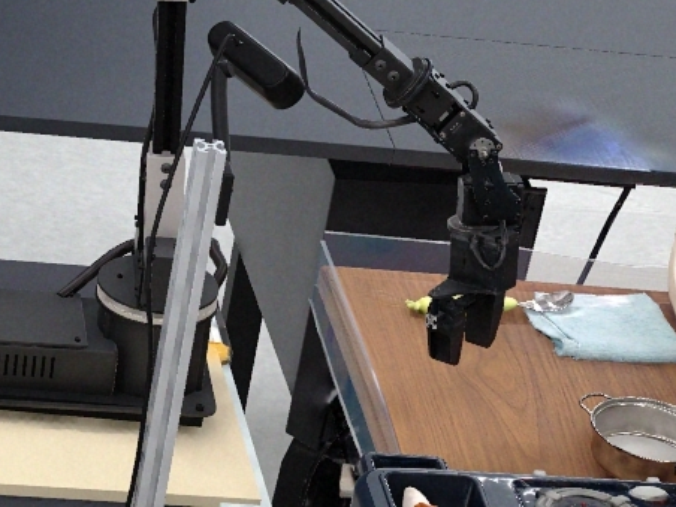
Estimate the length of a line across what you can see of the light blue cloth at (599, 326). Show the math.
True span ≈ 12.6 cm
Opposite edges: (531, 325), (672, 328)
Apparent span = √((672 − 531)² + (328 − 325)²) = 141 px
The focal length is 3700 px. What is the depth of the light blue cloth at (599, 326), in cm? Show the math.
Depth = focal length × true span ÷ apparent span = 3700 × 12.6 ÷ 141 = 330.6 cm
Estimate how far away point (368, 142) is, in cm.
327.3
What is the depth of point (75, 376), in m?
2.83
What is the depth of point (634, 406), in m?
2.96
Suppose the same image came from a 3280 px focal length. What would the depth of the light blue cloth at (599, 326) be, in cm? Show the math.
Depth = focal length × true span ÷ apparent span = 3280 × 12.6 ÷ 141 = 293.1 cm
